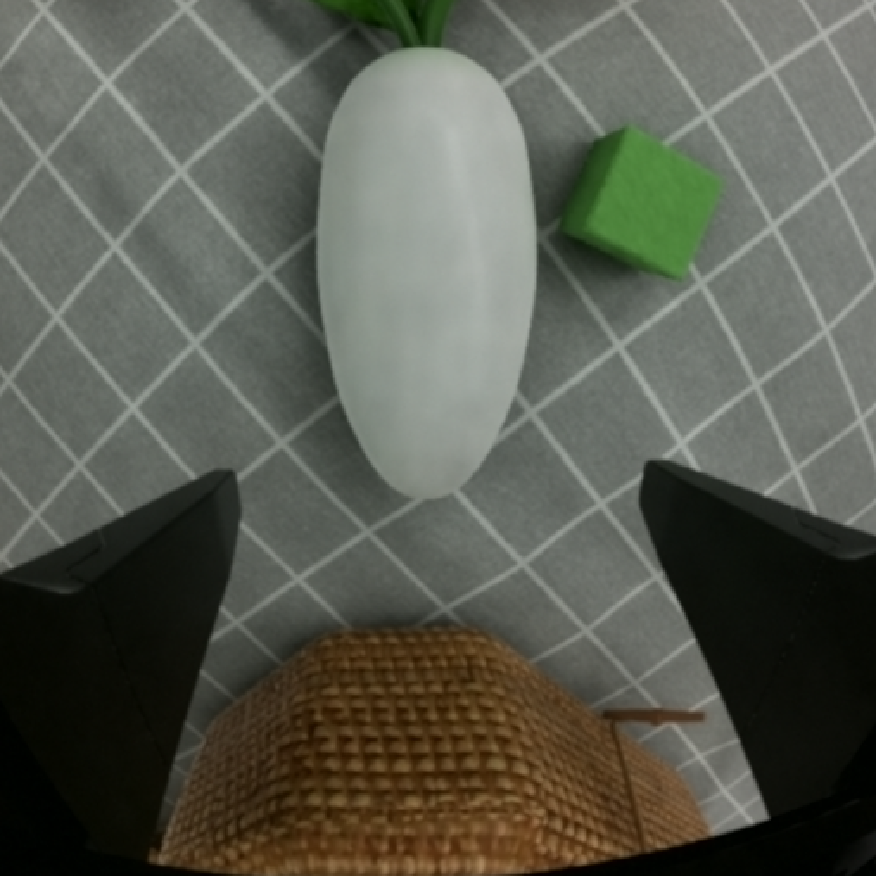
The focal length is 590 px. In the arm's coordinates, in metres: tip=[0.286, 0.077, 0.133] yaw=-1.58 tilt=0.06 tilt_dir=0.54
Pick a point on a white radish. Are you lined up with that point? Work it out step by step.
White radish: pixel (412, 113)
Going straight down, the gripper lands at: (436, 427)
Offset right in the picture ≈ -0.006 m
Offset up in the picture ≈ 0.077 m
Picture right, in the arm's axes = (cos(yaw), sin(yaw)) = (cos(-1.58), sin(-1.58)) = (-0.009, -1.000)
Picture up, in the arm's axes = (-sin(yaw), cos(yaw)) = (1.000, -0.009)
Move = offset right * picture right + offset up * picture up = -0.006 * (-0.009, -1.000) + 0.077 * (1.000, -0.009) = (0.077, 0.005) m
New position = tip + move = (0.286, 0.077) + (0.077, 0.005) = (0.363, 0.082) m
Distance to move = sqrt(0.077^2 + 0.005^2) = 0.077 m
Lined up (within 0.02 m)? 0.077 >= 0.02, so no
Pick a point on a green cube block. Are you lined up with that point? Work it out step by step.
Green cube block: pixel (650, 203)
Going straight down, the gripper lands at: (436, 427)
Offset right in the picture ≈ 0.061 m
Offset up in the picture ≈ 0.060 m
Picture right, in the arm's axes = (cos(yaw), sin(yaw)) = (cos(-1.58), sin(-1.58)) = (-0.009, -1.000)
Picture up, in the arm's axes = (-sin(yaw), cos(yaw)) = (1.000, -0.009)
Move = offset right * picture right + offset up * picture up = 0.061 * (-0.009, -1.000) + 0.060 * (1.000, -0.009) = (0.059, -0.062) m
New position = tip + move = (0.286, 0.077) + (0.059, -0.062) = (0.345, 0.015) m
Distance to move = sqrt(0.059^2 + (-0.062)^2) = 0.086 m
Lined up (within 0.02 m)? 0.086 >= 0.02, so no
